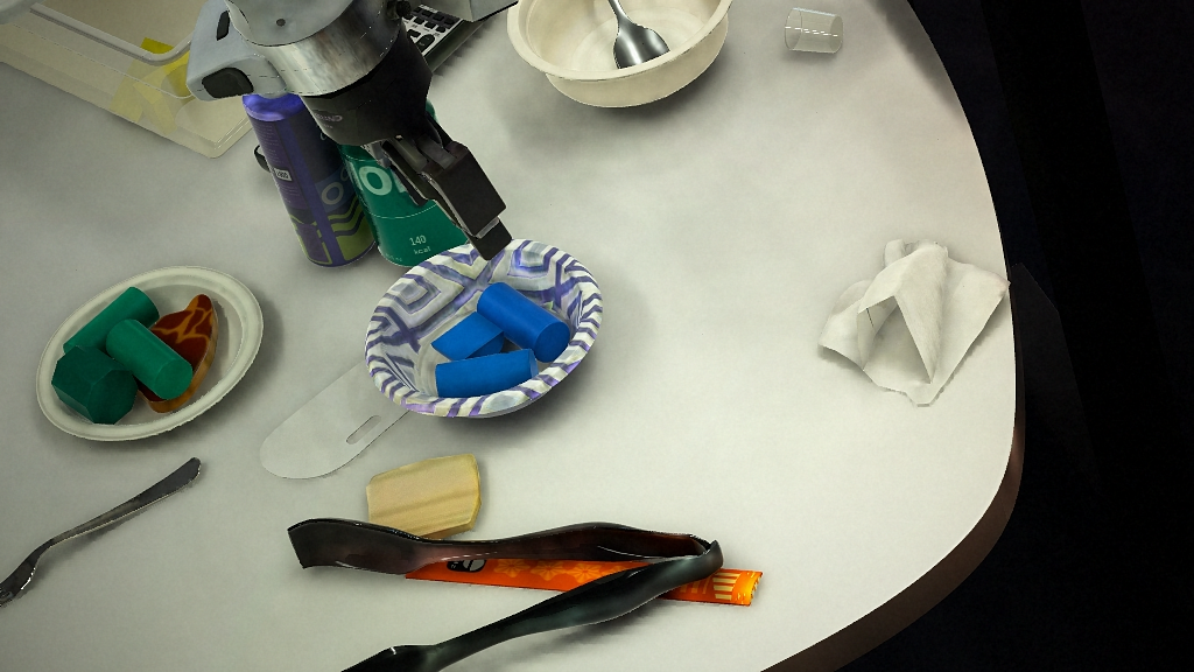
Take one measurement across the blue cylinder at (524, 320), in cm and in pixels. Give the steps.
Real size ≈ 2.8 cm
Edges: (510, 340), (536, 303)
Apparent size = sqrt((536 - 510)^2 + (340 - 303)^2) = 45 px
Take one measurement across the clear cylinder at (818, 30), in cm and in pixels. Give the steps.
Real size ≈ 3.9 cm
Edges: (784, 27), (842, 33)
Apparent size = sqrt((842 - 784)^2 + (33 - 27)^2) = 58 px
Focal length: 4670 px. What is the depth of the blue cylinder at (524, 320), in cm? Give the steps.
Depth = focal length * real size / apparent size = 4670 * 2.8 / 45 = 290.6 cm
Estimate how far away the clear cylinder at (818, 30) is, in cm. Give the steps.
Depth = focal length * real size / apparent size = 4670 * 3.9 / 58 = 314.0 cm
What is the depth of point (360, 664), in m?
2.701
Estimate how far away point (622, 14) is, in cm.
308.0
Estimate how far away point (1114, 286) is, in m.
3.432
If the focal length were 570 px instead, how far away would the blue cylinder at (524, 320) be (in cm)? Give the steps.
Depth = focal length * real size / apparent size = 570 * 2.8 / 45 = 35.5 cm
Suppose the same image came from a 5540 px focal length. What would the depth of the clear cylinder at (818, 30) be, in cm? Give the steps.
Depth = focal length * real size / apparent size = 5540 * 3.9 / 58 = 372.5 cm
